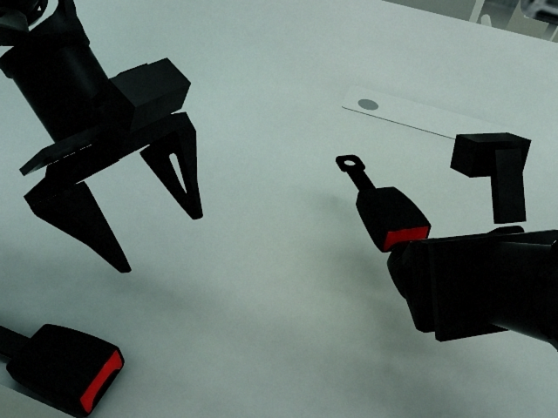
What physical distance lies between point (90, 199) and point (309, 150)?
0.39m

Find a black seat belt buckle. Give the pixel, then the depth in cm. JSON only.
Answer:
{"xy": [74, 366], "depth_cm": 32.1}

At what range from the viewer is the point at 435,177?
61.5cm

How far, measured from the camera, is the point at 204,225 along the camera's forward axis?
487mm

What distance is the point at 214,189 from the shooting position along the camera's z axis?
0.54 m

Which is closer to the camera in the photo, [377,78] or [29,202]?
[29,202]

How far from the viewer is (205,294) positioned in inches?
16.58

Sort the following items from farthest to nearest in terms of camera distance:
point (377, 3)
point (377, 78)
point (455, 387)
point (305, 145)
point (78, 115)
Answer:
point (377, 3) > point (377, 78) > point (305, 145) > point (455, 387) > point (78, 115)

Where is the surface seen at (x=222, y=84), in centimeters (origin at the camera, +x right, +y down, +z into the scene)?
(-9.7, -21.5, 73.1)

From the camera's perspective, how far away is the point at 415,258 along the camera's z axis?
0.31m

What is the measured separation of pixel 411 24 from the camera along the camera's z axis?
107.7 cm

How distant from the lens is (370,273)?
0.47 meters

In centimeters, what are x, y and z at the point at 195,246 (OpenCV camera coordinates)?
(-9.1, 4.0, 46.4)

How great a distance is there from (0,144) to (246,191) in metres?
0.32

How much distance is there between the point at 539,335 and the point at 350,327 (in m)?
0.20

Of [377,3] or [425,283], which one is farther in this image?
[377,3]

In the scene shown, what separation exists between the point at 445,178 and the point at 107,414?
51.3cm

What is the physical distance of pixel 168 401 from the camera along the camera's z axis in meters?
0.34
